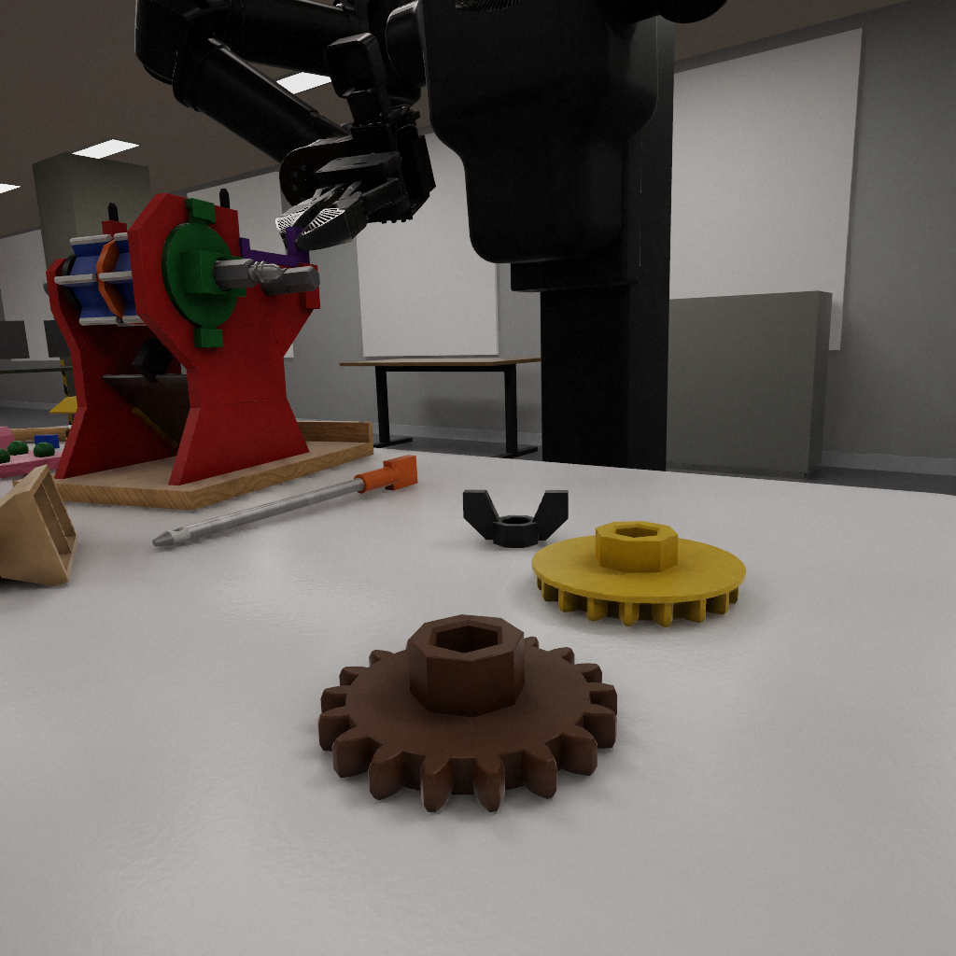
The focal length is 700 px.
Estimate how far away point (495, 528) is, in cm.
37.5
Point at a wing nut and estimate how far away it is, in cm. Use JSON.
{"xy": [550, 506], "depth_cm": 37.1}
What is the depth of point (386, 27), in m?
0.943
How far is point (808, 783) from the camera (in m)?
0.168
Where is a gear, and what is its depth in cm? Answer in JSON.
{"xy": [465, 689], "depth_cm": 18.2}
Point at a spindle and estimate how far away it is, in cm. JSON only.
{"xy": [403, 474], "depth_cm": 53.5}
